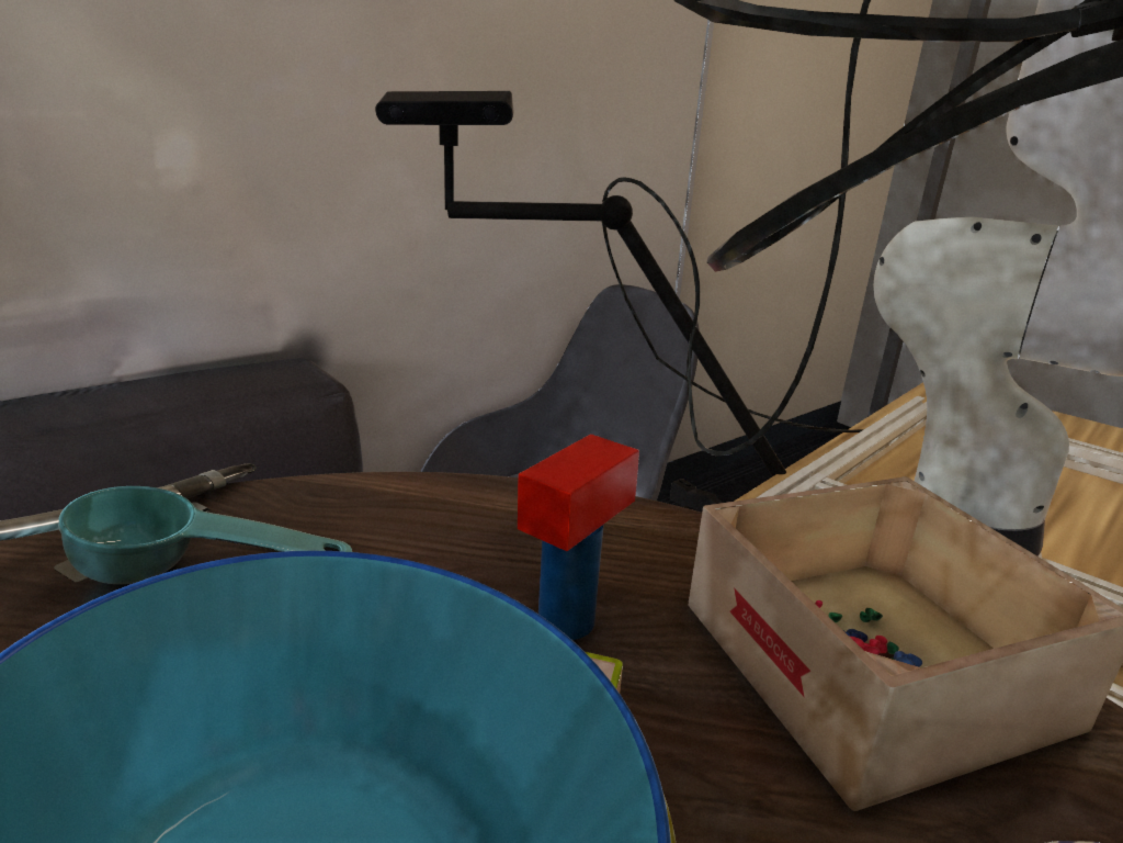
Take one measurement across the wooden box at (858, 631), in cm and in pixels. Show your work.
True size ≈ 15.1 cm
Opposite edges: (741, 671), (1052, 565)
Size in pixels = √((1052 − 741)² + (671 − 565)²) = 329 px
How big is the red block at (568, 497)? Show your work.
True size ≈ 6.8 cm
Opposite edges: (517, 526), (638, 459)
Size in pixels = √((638 − 517)² + (526 − 459)²) = 138 px
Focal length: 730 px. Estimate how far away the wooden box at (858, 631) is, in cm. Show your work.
Depth = focal length × true size ÷ size in pixels = 730 × 15.1 ÷ 329 = 33.5 cm
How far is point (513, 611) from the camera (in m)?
0.243
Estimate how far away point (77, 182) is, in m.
1.236
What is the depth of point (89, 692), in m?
0.203
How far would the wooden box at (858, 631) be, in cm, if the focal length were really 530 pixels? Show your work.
Depth = focal length × true size ÷ size in pixels = 530 × 15.1 ÷ 329 = 24.3 cm
